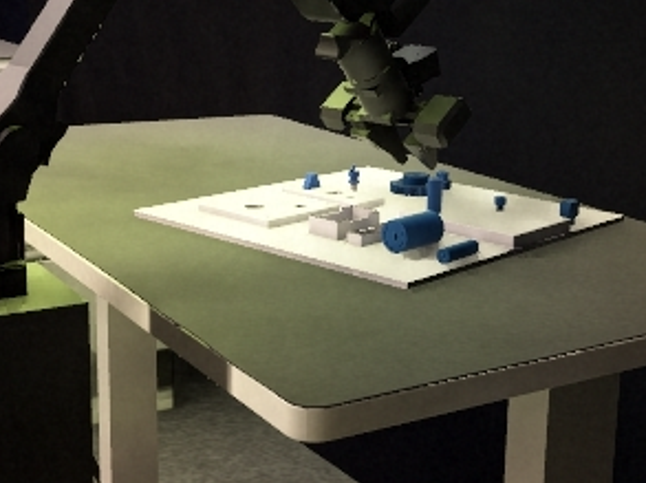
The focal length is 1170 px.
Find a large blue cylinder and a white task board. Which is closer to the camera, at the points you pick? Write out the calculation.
Large blue cylinder: at (408, 230), depth ≈ 110.9 cm
White task board: at (296, 219), depth ≈ 122.9 cm
Compare the depths: 110.9 < 122.9
Closer: large blue cylinder
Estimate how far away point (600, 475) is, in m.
1.012
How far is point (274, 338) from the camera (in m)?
0.889
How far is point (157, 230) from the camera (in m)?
1.205
